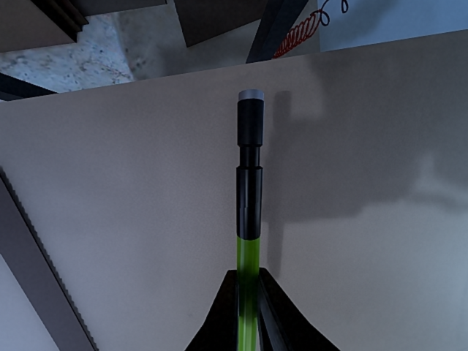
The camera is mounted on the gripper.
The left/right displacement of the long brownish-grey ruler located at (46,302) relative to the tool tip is 13.9cm left.
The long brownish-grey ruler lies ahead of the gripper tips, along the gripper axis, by 2.4cm.
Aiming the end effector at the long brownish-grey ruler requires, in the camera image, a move down.
